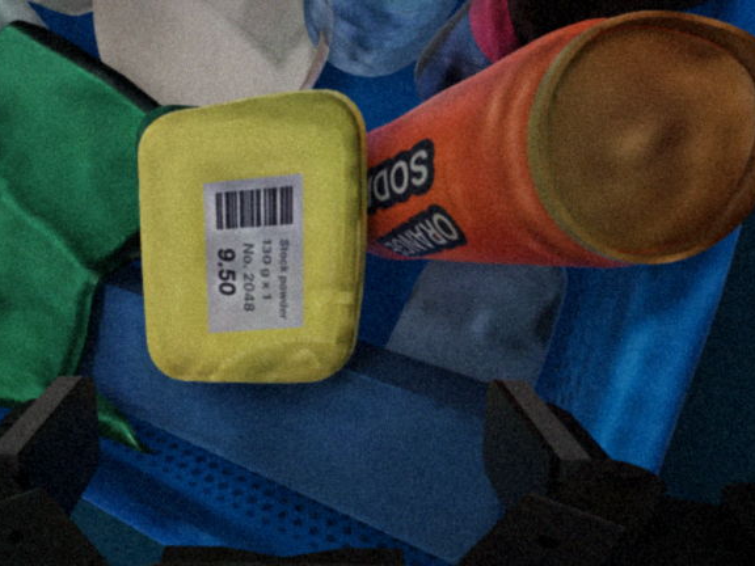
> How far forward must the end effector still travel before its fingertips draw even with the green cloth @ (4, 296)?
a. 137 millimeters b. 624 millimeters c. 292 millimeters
a
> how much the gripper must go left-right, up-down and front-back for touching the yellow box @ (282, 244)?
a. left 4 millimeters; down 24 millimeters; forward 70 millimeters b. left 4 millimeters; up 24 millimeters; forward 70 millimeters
b
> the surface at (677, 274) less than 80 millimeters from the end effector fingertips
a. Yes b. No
b
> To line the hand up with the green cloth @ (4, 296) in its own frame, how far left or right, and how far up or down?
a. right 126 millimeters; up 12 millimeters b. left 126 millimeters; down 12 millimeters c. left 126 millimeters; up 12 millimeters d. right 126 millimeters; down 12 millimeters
b
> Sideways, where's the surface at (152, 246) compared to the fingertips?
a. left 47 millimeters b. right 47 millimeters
a
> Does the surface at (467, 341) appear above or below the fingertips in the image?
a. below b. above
b
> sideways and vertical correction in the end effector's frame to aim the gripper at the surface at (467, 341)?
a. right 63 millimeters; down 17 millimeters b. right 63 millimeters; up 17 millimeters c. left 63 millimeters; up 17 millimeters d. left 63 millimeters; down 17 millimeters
a
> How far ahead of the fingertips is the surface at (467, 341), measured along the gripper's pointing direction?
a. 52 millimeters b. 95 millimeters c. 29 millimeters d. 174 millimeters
b
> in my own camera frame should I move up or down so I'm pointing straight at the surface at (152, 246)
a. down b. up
b
